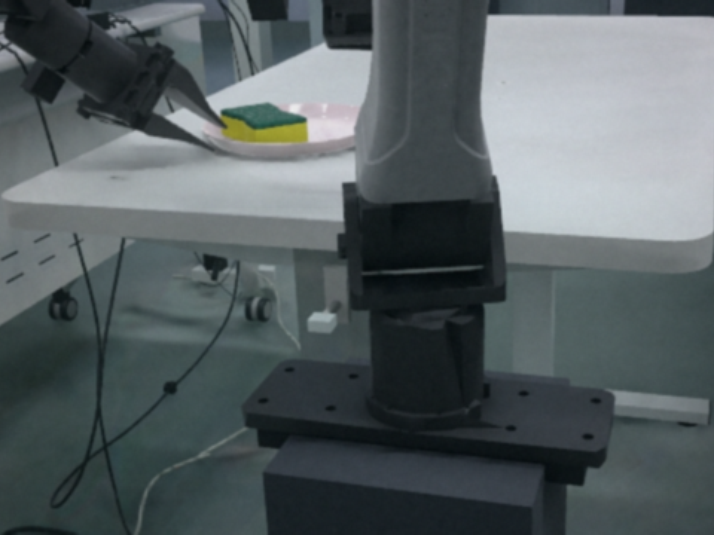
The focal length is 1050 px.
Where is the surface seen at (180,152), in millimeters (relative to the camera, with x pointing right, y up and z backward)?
(-175, 114, -1055)

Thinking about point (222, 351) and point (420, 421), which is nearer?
point (420, 421)

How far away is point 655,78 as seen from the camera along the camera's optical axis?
1.316 m

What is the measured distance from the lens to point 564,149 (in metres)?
1.004

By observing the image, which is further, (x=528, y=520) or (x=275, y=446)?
(x=275, y=446)

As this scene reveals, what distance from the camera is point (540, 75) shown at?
1364 millimetres

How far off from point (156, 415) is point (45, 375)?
0.349 meters

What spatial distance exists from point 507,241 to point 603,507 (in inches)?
43.05

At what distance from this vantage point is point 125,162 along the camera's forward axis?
102.5cm

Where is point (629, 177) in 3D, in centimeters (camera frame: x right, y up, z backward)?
(23.7, 7.8, -90.5)

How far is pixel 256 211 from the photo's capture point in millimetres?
859

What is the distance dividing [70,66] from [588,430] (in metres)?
0.607

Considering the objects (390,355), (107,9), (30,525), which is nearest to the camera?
(390,355)

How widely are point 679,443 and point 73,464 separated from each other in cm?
112.2

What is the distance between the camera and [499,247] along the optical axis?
0.544 meters

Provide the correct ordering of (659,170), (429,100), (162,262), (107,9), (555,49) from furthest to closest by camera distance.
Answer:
(162,262) → (107,9) → (555,49) → (659,170) → (429,100)

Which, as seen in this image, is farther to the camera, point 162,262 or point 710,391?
point 162,262

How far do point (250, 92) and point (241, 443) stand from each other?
887 millimetres

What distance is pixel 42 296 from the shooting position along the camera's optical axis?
1864 millimetres

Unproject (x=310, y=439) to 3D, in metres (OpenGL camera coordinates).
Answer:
(-0.025, -0.094, -0.576)

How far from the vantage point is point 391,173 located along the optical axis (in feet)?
1.654

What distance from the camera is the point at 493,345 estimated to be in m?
2.368

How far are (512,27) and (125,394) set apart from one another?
110.4 cm
